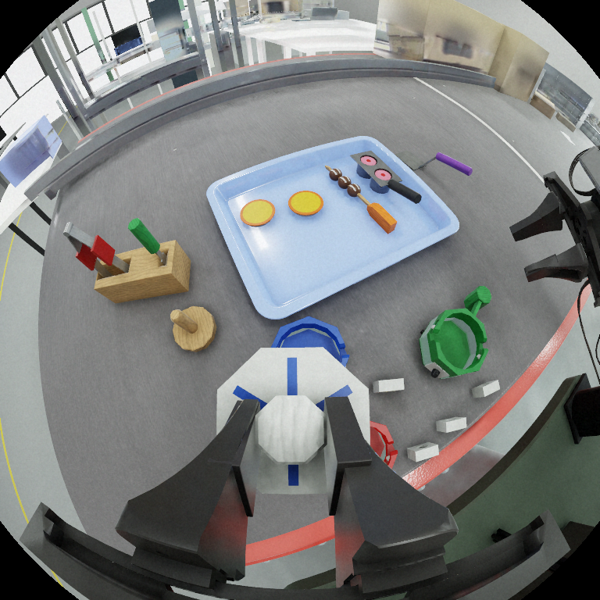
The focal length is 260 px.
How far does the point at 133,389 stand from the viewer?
0.286m

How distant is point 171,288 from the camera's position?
12.69 inches

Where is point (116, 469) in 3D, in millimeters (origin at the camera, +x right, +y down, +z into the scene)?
(-258, 238, 240)

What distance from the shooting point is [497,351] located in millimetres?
291

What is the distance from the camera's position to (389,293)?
0.330 meters

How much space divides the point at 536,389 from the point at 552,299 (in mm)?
1199

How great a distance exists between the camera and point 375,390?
0.901 feet

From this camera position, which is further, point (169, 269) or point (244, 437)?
point (169, 269)

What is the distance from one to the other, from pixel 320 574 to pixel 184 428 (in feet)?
1.063

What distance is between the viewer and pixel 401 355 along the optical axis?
11.75 inches

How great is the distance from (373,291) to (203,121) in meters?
0.608

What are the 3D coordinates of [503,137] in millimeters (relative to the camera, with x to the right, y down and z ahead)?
(666, -533, 529)

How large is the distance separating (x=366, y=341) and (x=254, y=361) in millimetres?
211

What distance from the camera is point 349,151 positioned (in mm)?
429

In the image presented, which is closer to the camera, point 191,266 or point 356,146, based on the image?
point 191,266

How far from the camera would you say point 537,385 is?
96.8cm

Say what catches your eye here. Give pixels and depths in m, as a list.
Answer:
- green container (453, 328): 0.294 m
- pan (368, 169): 0.380 m
- skewer (380, 217): 0.356 m
- wooden peg stand (189, 331): 0.295 m

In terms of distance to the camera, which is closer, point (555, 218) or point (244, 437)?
point (244, 437)
